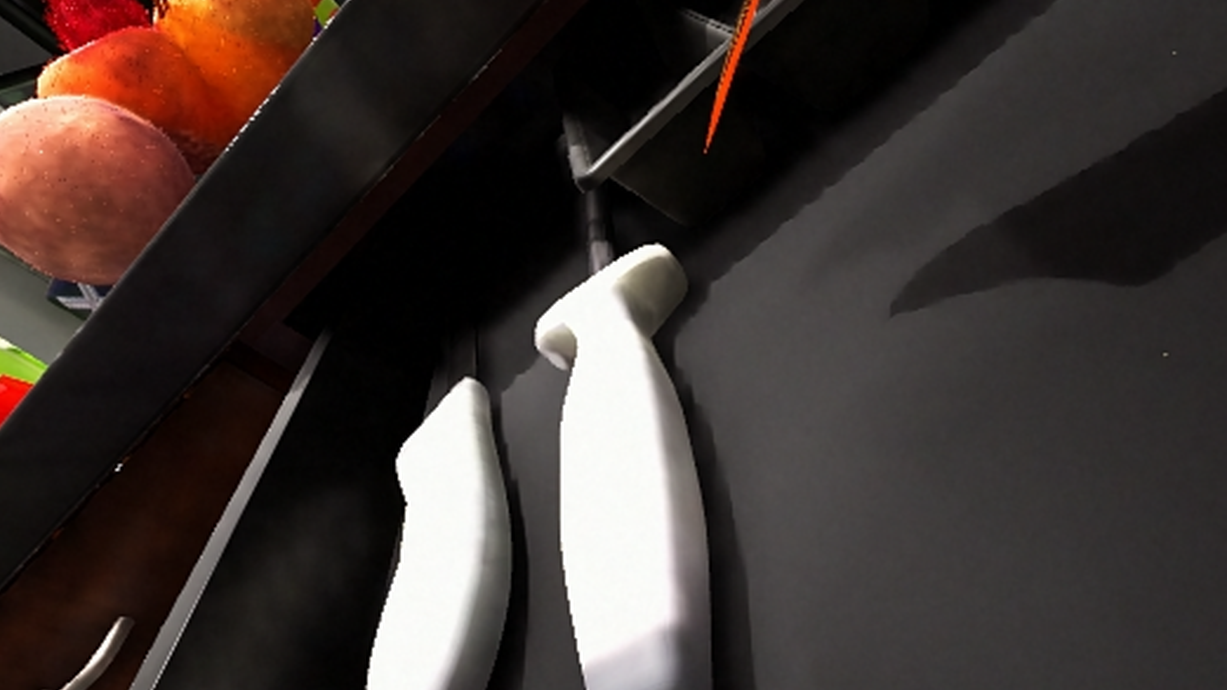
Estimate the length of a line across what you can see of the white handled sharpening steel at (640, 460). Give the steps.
True size ≈ 2.9 cm
Edge pixels: (561, 467), (691, 457)
Apparent size = √((691 - 561)² + (467 - 457)²) = 130 px
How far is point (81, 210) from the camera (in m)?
0.24
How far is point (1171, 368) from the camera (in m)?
0.09
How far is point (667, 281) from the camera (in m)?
0.18
